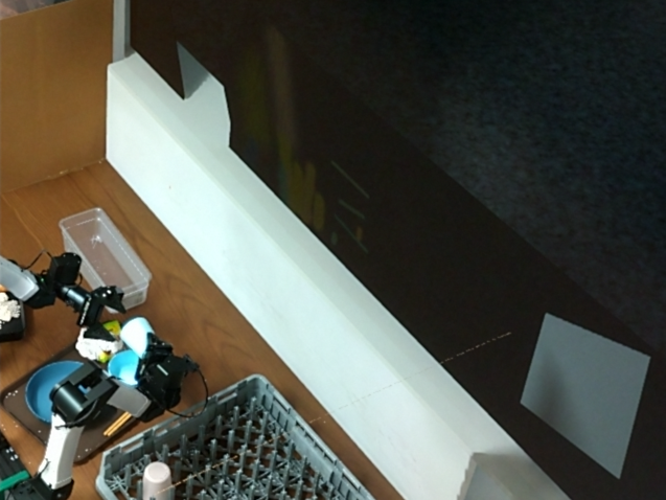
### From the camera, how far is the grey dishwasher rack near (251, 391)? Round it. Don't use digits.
three hundred twenty centimetres

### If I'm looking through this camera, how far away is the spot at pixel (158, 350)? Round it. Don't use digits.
three hundred centimetres

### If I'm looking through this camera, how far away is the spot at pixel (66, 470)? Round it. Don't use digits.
two hundred seventy-eight centimetres

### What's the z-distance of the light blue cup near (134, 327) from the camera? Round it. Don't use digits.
three hundred seven centimetres

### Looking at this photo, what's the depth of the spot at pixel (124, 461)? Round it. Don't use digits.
three hundred four centimetres

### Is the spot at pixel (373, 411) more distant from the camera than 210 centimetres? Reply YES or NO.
YES

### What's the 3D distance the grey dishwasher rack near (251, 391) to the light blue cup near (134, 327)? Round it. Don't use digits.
thirty-five centimetres

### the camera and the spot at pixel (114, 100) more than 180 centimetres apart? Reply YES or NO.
YES

